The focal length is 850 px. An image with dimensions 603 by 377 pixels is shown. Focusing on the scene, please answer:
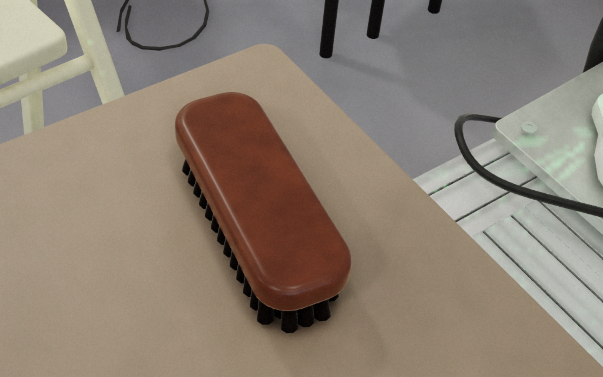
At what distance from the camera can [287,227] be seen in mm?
407

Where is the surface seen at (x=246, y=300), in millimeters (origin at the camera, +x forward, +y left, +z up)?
(426, 28, -57)

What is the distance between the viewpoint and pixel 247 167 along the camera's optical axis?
1.416ft

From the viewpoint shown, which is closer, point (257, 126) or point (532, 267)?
point (257, 126)

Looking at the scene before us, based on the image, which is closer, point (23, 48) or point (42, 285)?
point (42, 285)

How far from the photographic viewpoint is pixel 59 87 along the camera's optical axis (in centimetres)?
180.3

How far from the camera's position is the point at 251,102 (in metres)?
0.46

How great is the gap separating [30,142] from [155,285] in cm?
12.7

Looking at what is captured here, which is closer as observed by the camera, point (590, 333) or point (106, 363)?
point (106, 363)

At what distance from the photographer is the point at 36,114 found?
1.22m

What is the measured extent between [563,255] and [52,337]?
1.268 ft

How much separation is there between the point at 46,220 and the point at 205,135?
0.10m

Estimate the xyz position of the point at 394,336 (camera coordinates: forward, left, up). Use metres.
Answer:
(0.418, -0.046, -0.073)

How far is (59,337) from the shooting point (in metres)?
0.41

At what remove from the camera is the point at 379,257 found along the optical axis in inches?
17.71

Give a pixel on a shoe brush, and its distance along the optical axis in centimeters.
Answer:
(264, 188), 42.3 centimeters

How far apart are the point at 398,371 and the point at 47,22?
66.6 centimetres

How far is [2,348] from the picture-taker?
1.310ft
